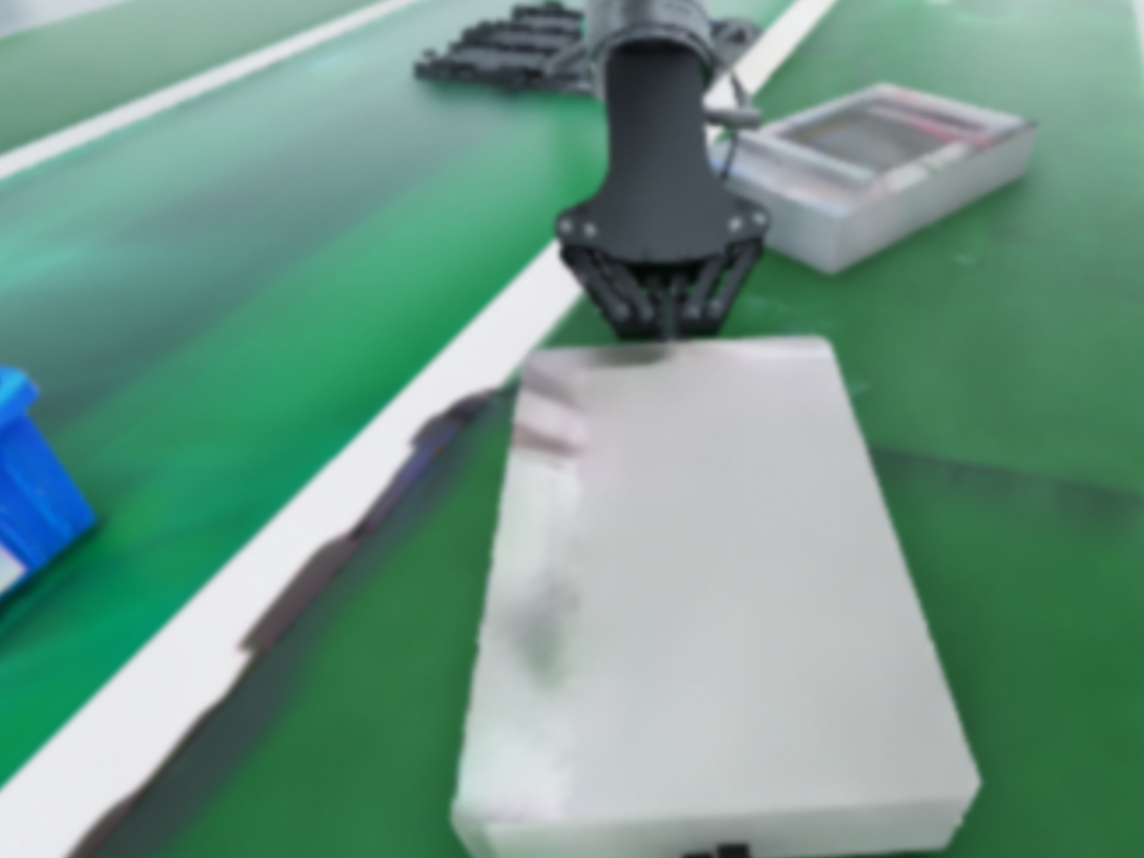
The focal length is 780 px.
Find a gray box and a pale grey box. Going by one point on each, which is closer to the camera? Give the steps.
Gray box: at (865, 197), depth ≈ 42.0 cm
Pale grey box: at (715, 499), depth ≈ 24.3 cm
Compare the depths: 24.3 < 42.0
Closer to the camera: pale grey box
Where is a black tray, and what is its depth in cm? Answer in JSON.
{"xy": [561, 64], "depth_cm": 67.4}
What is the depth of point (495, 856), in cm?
17.9
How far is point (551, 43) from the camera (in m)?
0.730
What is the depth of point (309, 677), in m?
0.249
